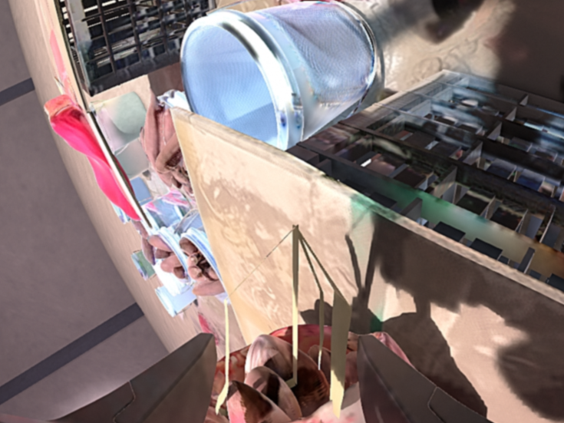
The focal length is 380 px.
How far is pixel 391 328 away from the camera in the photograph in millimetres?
202

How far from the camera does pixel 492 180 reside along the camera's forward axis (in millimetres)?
228

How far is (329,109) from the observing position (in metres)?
0.45

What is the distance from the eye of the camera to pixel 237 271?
35.1 cm

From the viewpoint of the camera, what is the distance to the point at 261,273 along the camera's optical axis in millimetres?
308

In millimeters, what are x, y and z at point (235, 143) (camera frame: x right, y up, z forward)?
(-29, 42, 232)

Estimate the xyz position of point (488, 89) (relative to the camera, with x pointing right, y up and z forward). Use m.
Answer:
(0.235, 0.137, 0.376)

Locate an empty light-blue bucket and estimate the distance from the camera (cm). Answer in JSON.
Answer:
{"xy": [260, 82], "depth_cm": 58.0}

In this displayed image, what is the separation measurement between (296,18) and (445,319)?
380mm

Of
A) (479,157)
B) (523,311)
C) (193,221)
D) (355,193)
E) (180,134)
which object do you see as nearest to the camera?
(523,311)

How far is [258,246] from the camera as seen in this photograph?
284 millimetres

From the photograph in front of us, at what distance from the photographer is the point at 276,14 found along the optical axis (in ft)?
1.34

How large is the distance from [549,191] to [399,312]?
0.32 m

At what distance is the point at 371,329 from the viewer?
0.22 metres

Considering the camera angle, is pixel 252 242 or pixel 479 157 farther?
pixel 479 157

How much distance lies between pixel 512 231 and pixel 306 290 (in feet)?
0.46

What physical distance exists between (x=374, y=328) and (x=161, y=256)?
1.14m

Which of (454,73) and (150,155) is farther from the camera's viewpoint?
(150,155)
